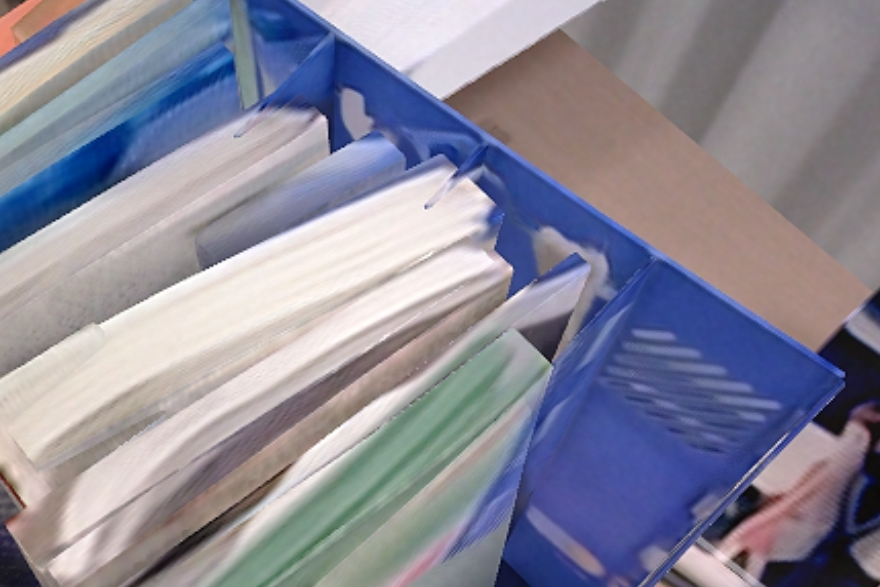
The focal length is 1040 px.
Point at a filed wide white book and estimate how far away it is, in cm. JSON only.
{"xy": [163, 374], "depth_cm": 36.4}
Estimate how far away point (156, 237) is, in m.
0.400
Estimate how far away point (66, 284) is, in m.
0.382
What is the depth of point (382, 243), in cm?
39.3
